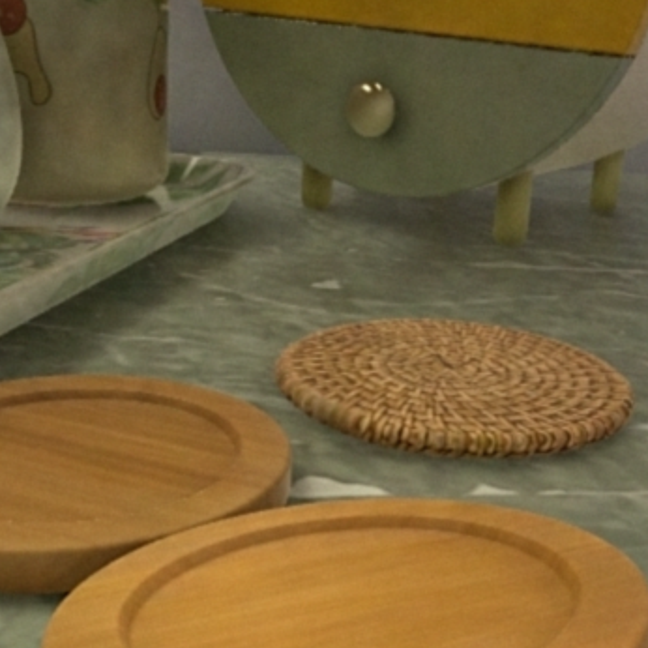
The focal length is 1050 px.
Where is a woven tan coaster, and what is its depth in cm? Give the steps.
Position in the image: (450, 390)
Endpoints: (275, 379), (634, 399)
Apparent span = sqrt((634 - 275)^2 + (399 - 379)^2) = 360 px
Real span ≈ 9.7 cm
Depth = focal length * real span / apparent span = 1050 * 9.7 / 360 = 28.3 cm
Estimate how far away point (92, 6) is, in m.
0.42
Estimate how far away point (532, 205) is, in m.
0.60
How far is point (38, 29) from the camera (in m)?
0.42
